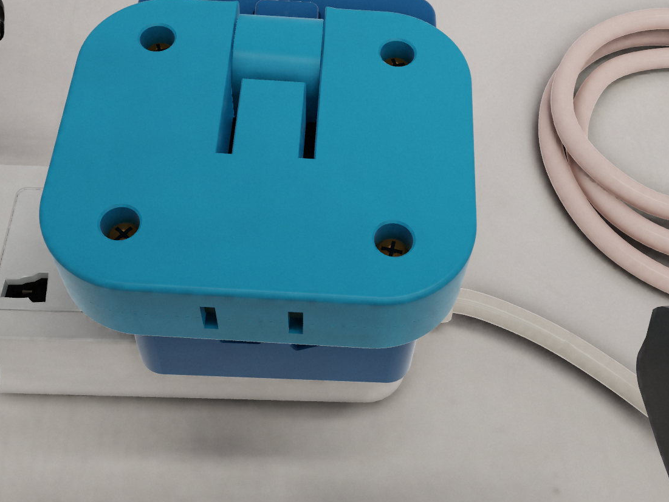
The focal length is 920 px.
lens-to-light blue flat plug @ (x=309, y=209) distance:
0.137 metres
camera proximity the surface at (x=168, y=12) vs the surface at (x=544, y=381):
The surface at (x=168, y=12)
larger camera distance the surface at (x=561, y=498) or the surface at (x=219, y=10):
The surface at (x=561, y=498)
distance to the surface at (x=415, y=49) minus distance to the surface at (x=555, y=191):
-0.120 metres
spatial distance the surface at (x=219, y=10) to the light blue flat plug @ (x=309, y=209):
0.043 metres
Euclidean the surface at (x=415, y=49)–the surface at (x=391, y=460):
0.114 metres
